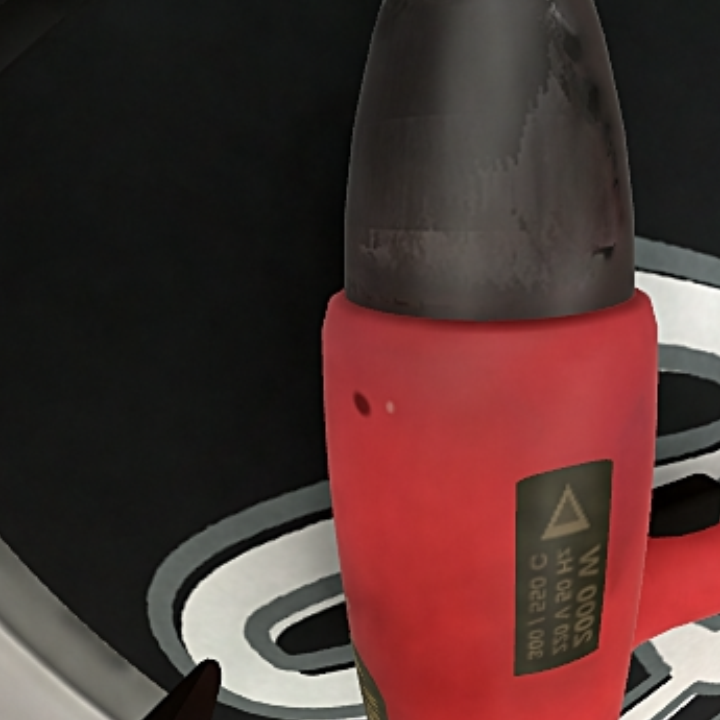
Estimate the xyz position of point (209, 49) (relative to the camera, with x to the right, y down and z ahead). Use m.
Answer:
(-0.044, -0.079, 0.135)

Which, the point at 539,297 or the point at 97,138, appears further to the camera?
the point at 97,138

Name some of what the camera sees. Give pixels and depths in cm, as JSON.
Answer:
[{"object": "red heat gun", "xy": [493, 72], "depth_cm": 8.2}]

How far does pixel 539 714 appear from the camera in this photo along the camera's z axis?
10.9 centimetres

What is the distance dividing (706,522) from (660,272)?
79 millimetres

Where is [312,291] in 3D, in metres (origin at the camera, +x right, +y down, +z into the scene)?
(-0.013, -0.018, 0.156)

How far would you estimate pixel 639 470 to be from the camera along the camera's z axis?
101mm

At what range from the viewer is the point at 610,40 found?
13.6 cm

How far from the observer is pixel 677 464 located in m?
0.179

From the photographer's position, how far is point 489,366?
0.088m

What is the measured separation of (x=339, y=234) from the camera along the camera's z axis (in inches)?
5.96

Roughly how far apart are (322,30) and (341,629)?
18.8 cm

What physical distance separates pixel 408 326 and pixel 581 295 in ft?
0.096

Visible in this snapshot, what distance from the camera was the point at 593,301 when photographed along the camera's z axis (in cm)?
9.2

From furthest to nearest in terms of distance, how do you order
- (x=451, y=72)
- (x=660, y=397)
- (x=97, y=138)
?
(x=660, y=397) > (x=97, y=138) > (x=451, y=72)

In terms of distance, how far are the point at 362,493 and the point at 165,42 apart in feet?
0.402

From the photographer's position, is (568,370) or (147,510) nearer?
(568,370)

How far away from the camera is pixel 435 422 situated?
0.093m
